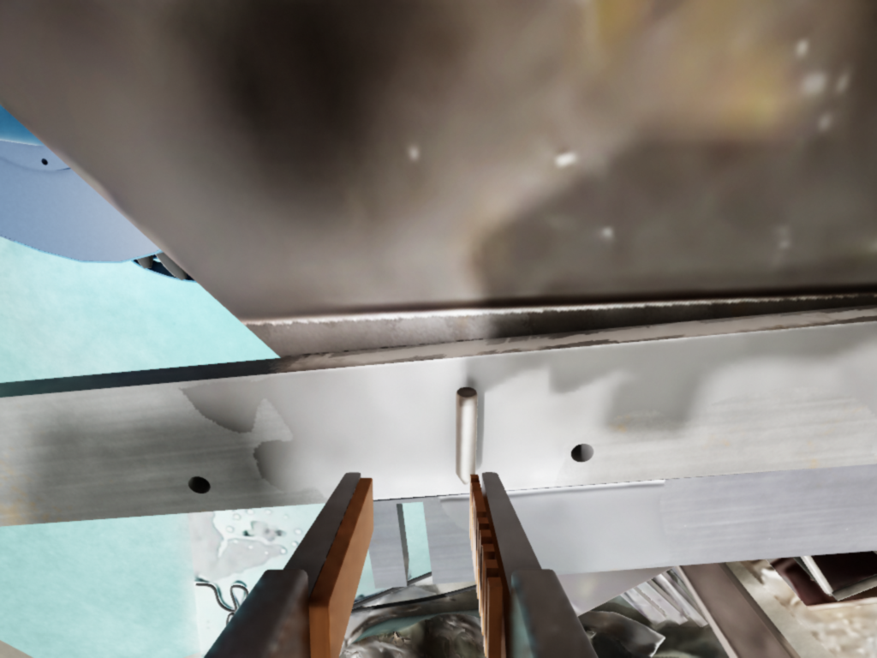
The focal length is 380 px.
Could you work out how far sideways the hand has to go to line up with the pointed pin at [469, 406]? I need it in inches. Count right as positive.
+0.6

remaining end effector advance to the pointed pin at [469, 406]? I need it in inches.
1.9

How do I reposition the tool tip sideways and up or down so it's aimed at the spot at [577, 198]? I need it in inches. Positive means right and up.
+2.2, +3.4

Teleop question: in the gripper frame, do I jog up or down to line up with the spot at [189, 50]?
up

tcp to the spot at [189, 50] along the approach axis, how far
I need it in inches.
1.5

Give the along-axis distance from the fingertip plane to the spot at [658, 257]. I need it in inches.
2.2

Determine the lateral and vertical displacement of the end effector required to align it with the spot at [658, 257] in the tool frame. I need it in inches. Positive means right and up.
+3.5, +2.6

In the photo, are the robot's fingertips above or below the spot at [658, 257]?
below

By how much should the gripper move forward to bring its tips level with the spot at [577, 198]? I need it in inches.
2.0

